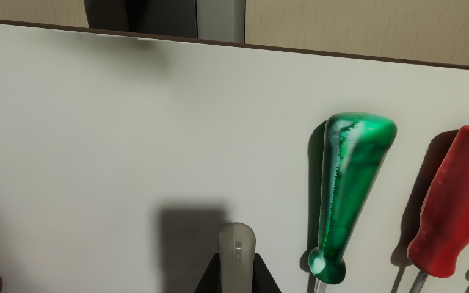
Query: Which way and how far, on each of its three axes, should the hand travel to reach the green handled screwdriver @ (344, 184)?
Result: 0.048 metres right, 0.034 metres up, 0.010 metres forward
